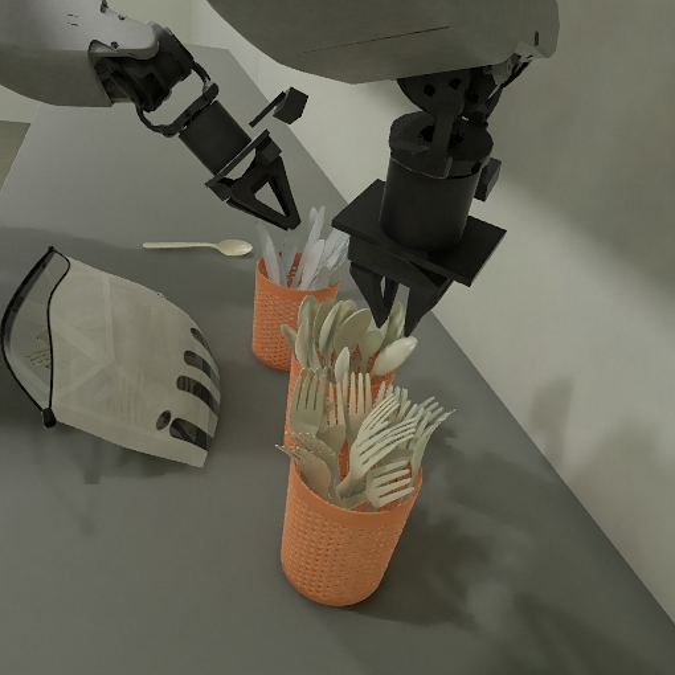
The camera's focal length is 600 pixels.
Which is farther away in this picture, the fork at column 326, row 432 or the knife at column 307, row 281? the knife
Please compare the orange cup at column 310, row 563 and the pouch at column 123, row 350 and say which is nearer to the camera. the orange cup
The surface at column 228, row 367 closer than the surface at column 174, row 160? yes
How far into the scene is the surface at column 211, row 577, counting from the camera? approx. 0.442 meters
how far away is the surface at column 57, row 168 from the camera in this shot approx. 1.067 meters
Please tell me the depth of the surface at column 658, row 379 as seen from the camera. approx. 0.489 meters
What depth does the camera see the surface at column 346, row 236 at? approx. 0.658 meters
